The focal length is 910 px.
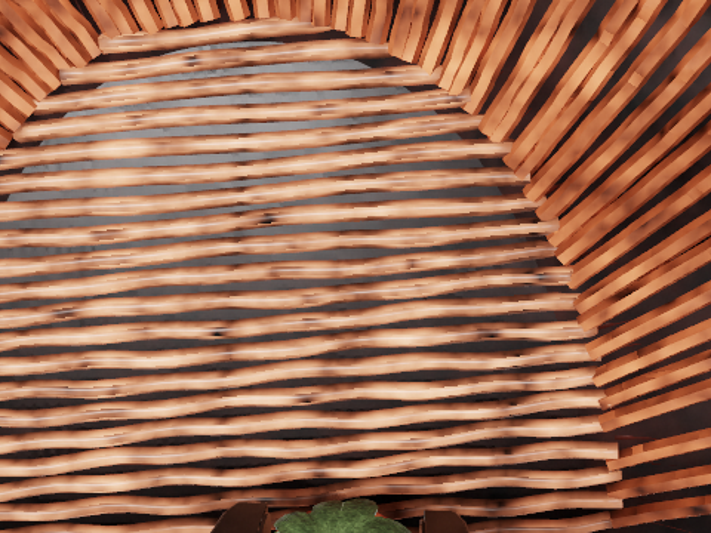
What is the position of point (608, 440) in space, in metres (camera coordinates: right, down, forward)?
(0.047, 0.032, 0.166)

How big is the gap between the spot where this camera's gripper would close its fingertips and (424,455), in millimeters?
24

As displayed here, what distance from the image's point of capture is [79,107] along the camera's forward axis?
0.162 metres

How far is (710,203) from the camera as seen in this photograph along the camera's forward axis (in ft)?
0.480

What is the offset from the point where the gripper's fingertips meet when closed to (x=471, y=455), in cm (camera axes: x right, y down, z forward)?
(2.3, -1.8, 0.5)

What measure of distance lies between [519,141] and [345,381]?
54mm

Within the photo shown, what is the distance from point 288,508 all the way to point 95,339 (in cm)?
4.7

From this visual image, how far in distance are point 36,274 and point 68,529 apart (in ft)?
0.160

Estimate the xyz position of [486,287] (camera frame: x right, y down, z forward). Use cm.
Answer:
(2.4, 0.4, 16.4)

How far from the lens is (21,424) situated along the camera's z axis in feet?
0.555

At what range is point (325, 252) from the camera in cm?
16.5

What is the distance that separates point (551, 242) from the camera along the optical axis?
15.9cm

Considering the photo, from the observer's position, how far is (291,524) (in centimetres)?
14.8

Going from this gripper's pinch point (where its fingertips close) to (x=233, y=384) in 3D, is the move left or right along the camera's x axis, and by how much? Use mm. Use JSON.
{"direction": "left", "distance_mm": 20}

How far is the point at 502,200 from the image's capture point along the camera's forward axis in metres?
0.158

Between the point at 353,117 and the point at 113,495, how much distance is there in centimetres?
8.4

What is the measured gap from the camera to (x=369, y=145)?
0.162 metres

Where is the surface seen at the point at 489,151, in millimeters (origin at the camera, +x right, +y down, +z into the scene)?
(23, -20, 157)

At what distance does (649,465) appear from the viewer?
164 mm

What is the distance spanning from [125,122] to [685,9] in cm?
9.4

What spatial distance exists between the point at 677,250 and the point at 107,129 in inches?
3.94
